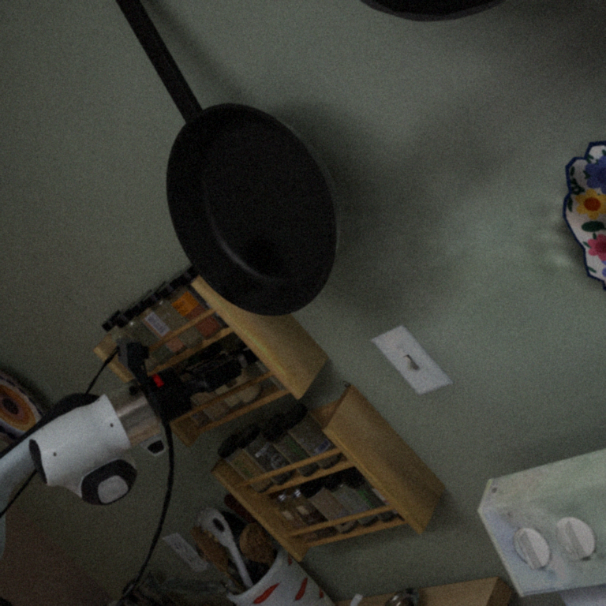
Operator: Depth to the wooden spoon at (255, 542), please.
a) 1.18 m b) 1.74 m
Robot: b)
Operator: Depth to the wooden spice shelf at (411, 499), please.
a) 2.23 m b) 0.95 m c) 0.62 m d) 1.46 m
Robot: d)
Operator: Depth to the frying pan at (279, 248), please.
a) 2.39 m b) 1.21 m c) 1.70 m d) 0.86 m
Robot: b)
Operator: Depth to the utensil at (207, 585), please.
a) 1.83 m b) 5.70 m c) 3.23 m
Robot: a)
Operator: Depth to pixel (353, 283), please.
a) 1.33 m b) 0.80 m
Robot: a)
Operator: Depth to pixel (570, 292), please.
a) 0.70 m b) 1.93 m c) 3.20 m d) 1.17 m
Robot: d)
